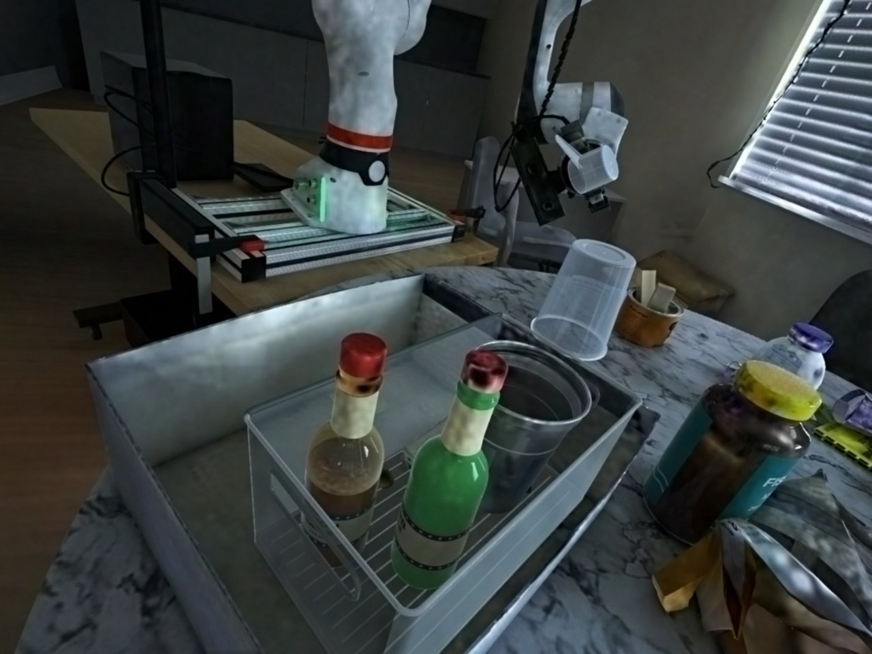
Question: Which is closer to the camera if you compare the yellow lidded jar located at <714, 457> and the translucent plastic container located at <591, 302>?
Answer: the yellow lidded jar

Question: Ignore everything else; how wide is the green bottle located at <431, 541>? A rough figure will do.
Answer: 2 in

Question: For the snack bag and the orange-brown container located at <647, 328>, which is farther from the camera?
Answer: the orange-brown container

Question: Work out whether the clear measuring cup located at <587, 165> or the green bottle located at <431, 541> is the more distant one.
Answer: the clear measuring cup

